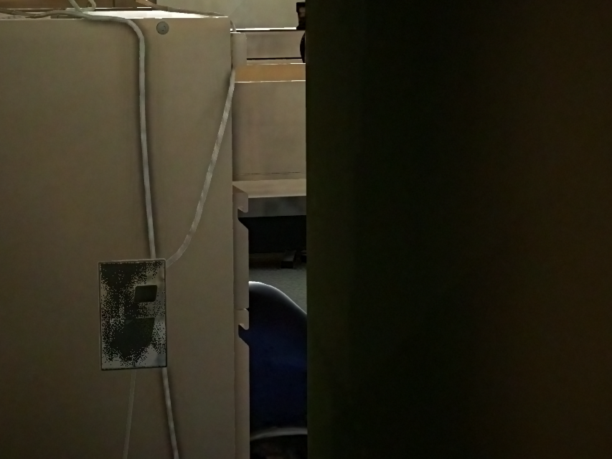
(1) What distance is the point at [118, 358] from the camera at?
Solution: ~1.91 metres
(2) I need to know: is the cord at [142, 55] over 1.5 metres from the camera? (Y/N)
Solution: Y
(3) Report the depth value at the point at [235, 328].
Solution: ~2.23 metres
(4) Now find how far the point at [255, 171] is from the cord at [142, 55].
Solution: ~0.21 metres
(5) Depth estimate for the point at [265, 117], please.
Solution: ~2.22 metres
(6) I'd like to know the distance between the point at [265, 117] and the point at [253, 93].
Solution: ~0.03 metres
